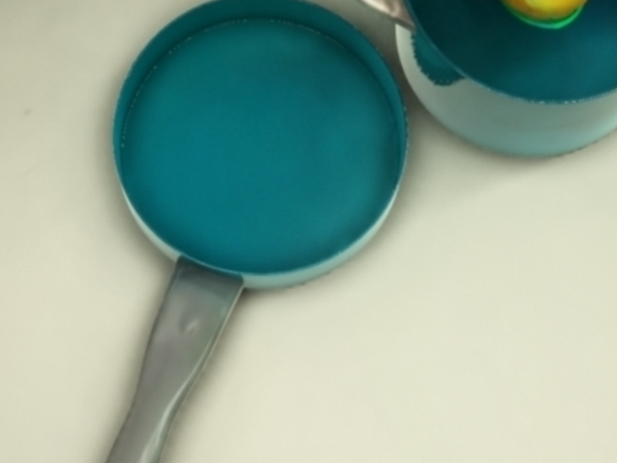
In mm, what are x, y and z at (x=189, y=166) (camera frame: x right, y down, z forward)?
(-47, -25, 1252)

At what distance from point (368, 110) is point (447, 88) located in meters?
0.057

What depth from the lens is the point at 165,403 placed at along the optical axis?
1.202 m

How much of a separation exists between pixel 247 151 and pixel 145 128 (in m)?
0.041

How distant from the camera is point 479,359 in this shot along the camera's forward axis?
1.236 metres

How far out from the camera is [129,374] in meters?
1.232

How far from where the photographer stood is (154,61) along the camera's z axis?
4.133 feet

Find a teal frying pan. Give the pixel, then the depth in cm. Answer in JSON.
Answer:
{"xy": [276, 164], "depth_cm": 125.2}

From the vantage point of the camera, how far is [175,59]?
126.3 cm

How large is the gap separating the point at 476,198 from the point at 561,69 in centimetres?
6.3

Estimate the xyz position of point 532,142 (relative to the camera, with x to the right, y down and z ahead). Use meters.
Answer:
(0.087, -0.034, 1.233)

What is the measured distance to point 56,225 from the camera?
1247mm

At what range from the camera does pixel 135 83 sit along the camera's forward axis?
4.106ft

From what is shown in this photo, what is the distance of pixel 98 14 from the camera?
1269mm

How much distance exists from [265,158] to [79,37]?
0.089 meters
